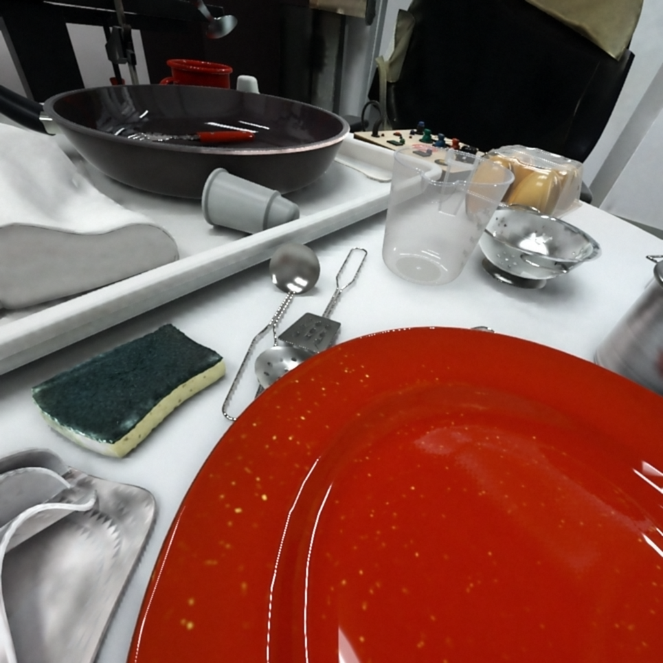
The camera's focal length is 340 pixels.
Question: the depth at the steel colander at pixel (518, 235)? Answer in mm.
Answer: Approx. 327 mm.

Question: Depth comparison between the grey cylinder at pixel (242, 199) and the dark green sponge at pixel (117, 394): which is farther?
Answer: The grey cylinder.

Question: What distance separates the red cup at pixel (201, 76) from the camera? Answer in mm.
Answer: Approx. 490 mm.

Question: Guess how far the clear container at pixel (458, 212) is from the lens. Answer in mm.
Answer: Approx. 222 mm.

